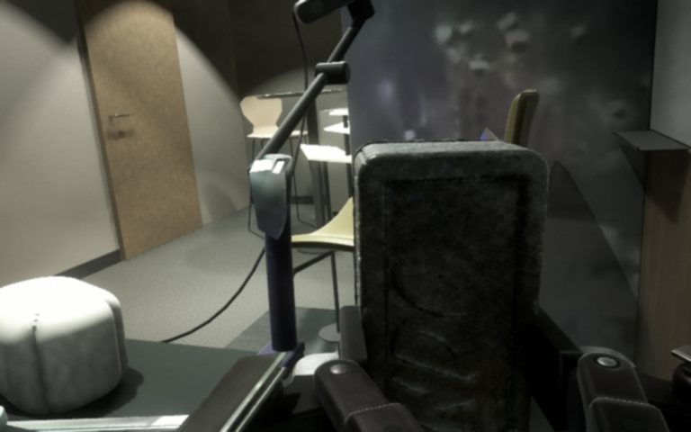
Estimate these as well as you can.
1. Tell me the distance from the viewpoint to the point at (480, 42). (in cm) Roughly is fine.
128 cm
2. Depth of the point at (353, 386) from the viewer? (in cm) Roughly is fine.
11 cm
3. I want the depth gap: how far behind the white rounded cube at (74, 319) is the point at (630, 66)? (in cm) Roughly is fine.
72 cm
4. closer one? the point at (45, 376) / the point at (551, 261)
the point at (45, 376)
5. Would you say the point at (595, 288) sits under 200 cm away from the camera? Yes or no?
yes
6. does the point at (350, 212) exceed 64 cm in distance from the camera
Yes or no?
yes
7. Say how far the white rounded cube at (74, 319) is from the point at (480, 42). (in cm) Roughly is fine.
114 cm
